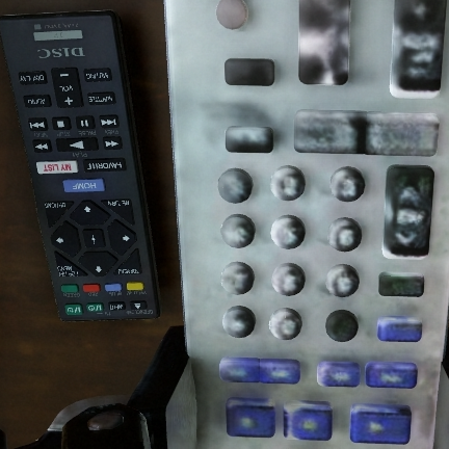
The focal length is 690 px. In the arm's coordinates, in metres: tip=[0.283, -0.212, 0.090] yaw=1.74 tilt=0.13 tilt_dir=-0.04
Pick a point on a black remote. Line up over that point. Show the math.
Black remote: at (77, 151)
Where the gripper would land: (323, 190)
Gap right in the image ≈ -0.097 m
Gap up in the image ≈ 0.012 m
Image right, in the arm's axes = (cos(yaw), sin(yaw)) = (cos(1.74), sin(1.74)) = (-0.168, 0.986)
Image up, in the arm's axes = (-sin(yaw), cos(yaw)) = (-0.986, -0.168)
Move = gap right * image right + gap up * image up = -0.097 * (-0.168, 0.986) + 0.012 * (-0.986, -0.168) = (0.004, -0.098) m
Goal = tip + move = (0.283, -0.212) + (0.004, -0.098) = (0.287, -0.310) m
Distance to move = sqrt(0.004^2 + (-0.098)^2) = 0.098 m
Lined up already (within 0.02 m)? 0.098 >= 0.02, so no
